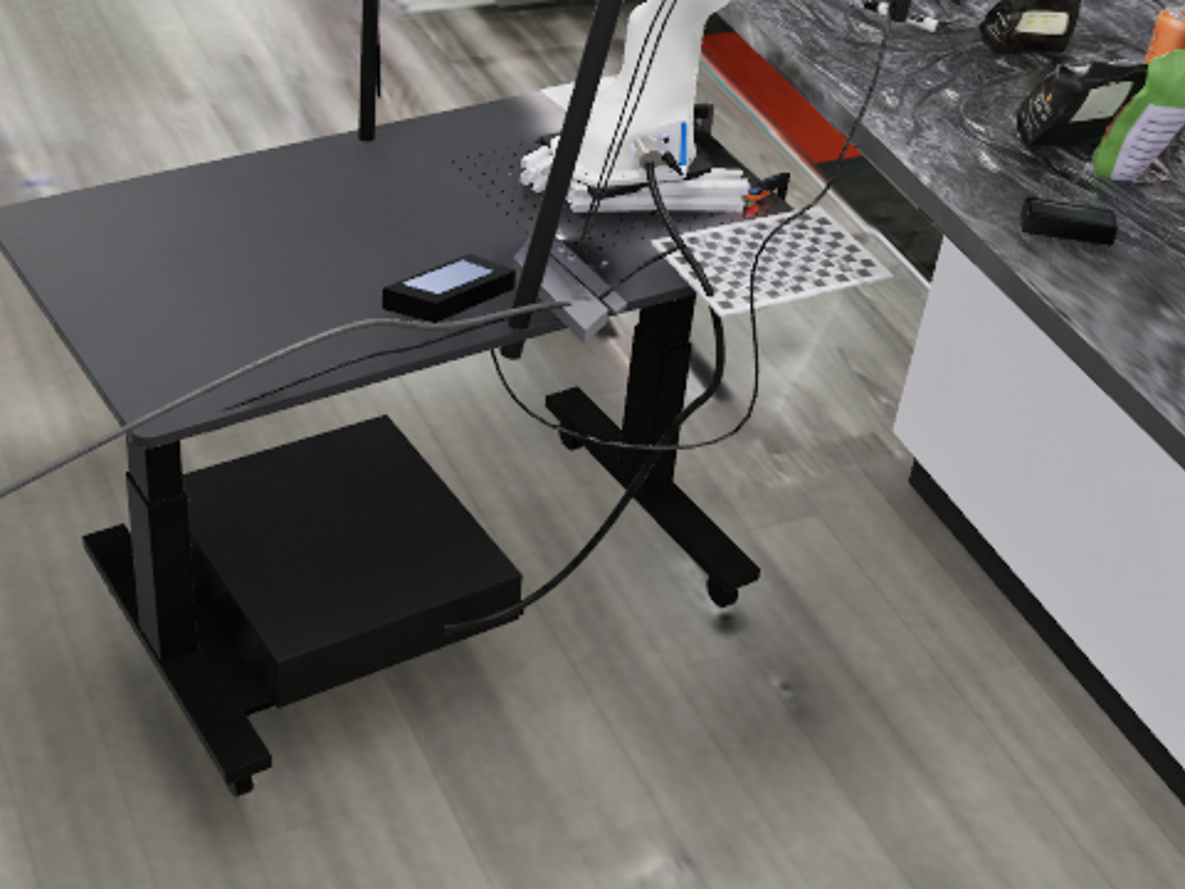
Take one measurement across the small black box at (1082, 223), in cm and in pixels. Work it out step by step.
Real span ~ 12.9 cm
Opposite edges: (1020, 213), (1118, 229)
Span in the image = sqrt((1118 - 1020)**2 + (229 - 213)**2) = 99 px
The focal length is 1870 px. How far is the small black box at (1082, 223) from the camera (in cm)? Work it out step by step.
Distance from the camera = focal length * real span / span in the image = 1870 * 12.9 / 99 = 243.7 cm
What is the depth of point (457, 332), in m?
2.469
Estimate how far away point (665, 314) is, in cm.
305.0
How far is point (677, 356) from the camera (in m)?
3.102
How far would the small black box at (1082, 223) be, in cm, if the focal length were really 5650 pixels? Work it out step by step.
Distance from the camera = focal length * real span / span in the image = 5650 * 12.9 / 99 = 736.2 cm
